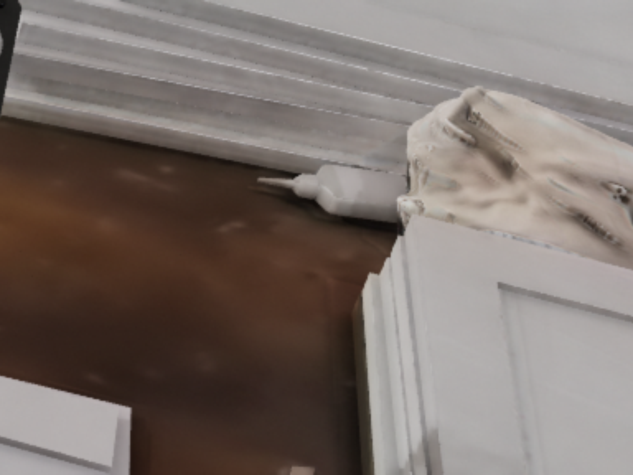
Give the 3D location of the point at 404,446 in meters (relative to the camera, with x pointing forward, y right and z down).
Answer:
(1.691, 0.050, 0.118)

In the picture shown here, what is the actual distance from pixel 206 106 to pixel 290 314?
0.175 m

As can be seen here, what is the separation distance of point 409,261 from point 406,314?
0.160ft

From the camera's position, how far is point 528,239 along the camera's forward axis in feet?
6.129

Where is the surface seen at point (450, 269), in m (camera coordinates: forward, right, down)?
(1.790, 0.081, 0.019)

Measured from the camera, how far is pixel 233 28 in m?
1.938

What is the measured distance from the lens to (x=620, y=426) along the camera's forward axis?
1722 millimetres

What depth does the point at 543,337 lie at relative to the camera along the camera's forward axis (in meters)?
1.772

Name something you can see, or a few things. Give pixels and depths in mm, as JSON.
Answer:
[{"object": "stacked panel", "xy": [205, 144], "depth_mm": 1948}, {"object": "white panel", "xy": [175, 58], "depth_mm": 1923}, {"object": "glue bottle", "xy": [381, 203], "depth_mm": 1946}]

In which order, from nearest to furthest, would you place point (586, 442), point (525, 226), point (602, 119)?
point (586, 442)
point (525, 226)
point (602, 119)

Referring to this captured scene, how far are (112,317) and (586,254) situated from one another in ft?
1.050

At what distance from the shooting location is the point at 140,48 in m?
1.914

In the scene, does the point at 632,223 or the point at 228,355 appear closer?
the point at 228,355

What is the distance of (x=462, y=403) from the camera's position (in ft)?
5.512

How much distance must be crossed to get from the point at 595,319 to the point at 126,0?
0.372m

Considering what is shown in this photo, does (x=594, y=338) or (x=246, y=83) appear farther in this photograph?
(x=246, y=83)

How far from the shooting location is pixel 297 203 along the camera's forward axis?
6.379 ft

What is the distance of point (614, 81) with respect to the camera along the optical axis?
6.614 ft
